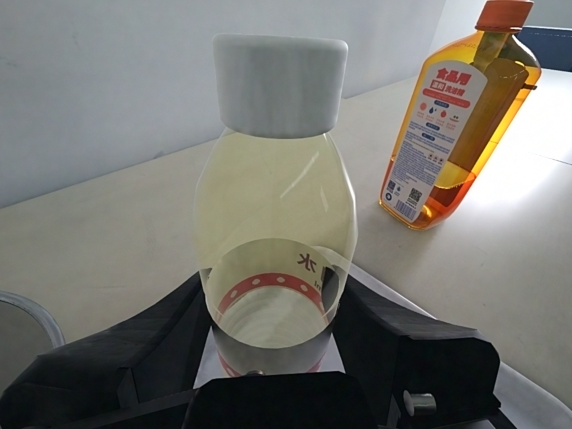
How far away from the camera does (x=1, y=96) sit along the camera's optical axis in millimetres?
296

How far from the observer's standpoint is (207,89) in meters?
0.467

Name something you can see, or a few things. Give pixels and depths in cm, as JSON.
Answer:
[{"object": "water bottle", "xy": [277, 206], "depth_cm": 5.7}, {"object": "orange soap bottle", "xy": [465, 83], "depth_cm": 22.9}]

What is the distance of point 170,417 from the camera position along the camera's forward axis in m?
0.041

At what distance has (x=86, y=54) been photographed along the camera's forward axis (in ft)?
1.082

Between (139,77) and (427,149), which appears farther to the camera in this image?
(139,77)

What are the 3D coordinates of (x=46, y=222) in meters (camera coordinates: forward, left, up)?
(0.327, 0.316, -0.010)

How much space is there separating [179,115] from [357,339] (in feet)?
1.594

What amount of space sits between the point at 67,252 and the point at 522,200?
0.646 metres

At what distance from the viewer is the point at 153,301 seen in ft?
0.809

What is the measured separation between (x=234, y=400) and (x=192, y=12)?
0.518 m

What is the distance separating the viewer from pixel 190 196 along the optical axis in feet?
1.238

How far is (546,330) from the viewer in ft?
0.776

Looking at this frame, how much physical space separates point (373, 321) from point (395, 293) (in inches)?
7.96

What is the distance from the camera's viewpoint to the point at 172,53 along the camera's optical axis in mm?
399

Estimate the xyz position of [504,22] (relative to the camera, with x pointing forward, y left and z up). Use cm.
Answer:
(21.1, -18.6, 16.4)

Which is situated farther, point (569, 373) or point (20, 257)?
point (20, 257)
